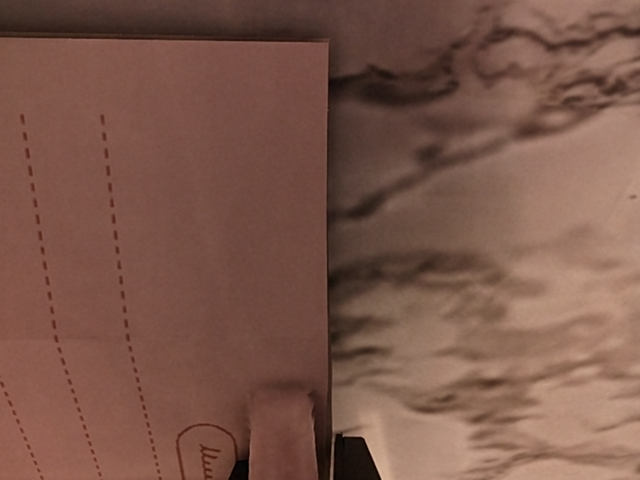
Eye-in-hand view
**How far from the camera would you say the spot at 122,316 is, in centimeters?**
7.3 cm

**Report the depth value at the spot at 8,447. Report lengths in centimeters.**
8.4 cm

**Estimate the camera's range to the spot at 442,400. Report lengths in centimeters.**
13.5 cm

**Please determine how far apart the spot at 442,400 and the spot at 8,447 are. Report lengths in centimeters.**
8.8 cm

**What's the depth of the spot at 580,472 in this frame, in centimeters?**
15.4 cm

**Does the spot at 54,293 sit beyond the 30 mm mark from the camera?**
Yes

